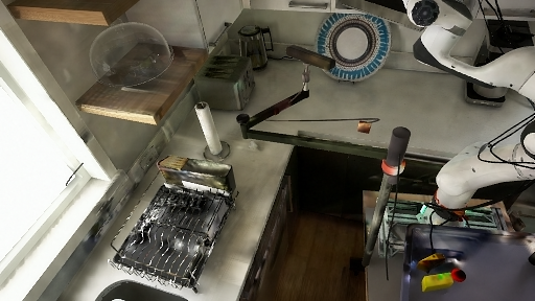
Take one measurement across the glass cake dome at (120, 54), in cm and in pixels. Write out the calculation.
Real size ≈ 24.4 cm
Opposite edges: (93, 68), (160, 34)
Apparent size = sqrt((160 - 93)^2 + (68 - 34)^2) = 75 px
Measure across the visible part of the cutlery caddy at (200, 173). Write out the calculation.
Real size ≈ 33.6 cm
Opposite edges: (157, 167), (234, 179)
Apparent size = sqrt((234 - 157)^2 + (179 - 167)^2) = 78 px
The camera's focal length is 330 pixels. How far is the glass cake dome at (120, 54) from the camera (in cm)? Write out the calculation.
Distance = focal length * real size / apparent size = 330 * 24.4 / 75 = 107.4 cm
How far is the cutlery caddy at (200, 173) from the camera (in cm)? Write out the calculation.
Distance = focal length * real size / apparent size = 330 * 33.6 / 78 = 142.2 cm
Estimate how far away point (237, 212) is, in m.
1.421
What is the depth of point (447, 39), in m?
0.943
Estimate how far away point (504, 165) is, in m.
0.977
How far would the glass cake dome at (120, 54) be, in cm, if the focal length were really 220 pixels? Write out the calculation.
Distance = focal length * real size / apparent size = 220 * 24.4 / 75 = 71.6 cm
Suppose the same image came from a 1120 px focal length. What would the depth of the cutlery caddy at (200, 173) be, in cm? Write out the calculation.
Distance = focal length * real size / apparent size = 1120 * 33.6 / 78 = 482.5 cm
